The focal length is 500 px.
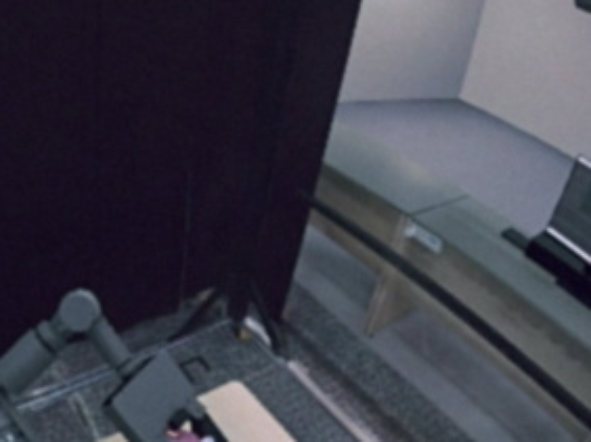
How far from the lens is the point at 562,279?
2.078 meters

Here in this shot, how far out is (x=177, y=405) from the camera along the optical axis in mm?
892

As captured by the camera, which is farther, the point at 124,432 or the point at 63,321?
the point at 124,432

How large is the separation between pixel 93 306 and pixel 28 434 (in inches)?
10.13

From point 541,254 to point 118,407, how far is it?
2001 mm

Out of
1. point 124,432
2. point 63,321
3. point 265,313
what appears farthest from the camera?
point 265,313

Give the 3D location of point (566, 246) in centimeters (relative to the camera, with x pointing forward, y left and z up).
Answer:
(204.8, -123.7, -7.9)

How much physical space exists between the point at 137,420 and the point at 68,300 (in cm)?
25.2

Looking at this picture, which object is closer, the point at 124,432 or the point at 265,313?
the point at 124,432

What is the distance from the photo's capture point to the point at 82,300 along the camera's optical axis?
0.766 metres

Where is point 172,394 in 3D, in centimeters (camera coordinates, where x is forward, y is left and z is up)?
(89.6, 23.3, -33.4)

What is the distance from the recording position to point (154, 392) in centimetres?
86.5

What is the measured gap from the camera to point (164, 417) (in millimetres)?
856

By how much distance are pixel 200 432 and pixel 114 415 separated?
0.199m

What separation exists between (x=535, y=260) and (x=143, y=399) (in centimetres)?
194.9

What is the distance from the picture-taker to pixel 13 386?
73.0 centimetres

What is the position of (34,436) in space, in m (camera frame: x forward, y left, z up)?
(0.717, 0.446, -0.366)

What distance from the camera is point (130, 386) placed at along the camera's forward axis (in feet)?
2.730

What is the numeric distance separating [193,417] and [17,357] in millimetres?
368

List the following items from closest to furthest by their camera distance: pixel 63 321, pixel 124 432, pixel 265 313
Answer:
1. pixel 63 321
2. pixel 124 432
3. pixel 265 313

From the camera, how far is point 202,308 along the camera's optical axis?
7.613 feet

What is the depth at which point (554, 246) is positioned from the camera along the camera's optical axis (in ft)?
7.099
